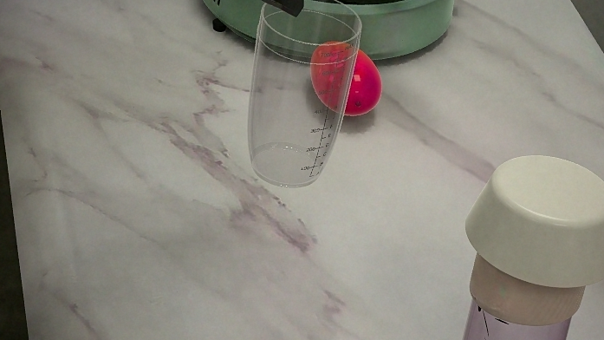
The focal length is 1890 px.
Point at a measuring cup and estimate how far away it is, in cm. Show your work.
Location: (278, 142)
Endpoints: (250, 86), (347, 98)
Size in the image = √((347 − 250)² + (98 − 86)²) = 98 px
Physical size ≈ 8.3 cm
Depth = focal length × physical size ÷ size in the image = 1890 × 8.3 ÷ 98 = 160.1 cm
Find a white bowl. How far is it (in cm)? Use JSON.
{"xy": [529, 217], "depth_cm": 137.4}
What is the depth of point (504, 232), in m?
1.387
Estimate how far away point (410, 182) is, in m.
1.772
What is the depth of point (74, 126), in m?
1.771
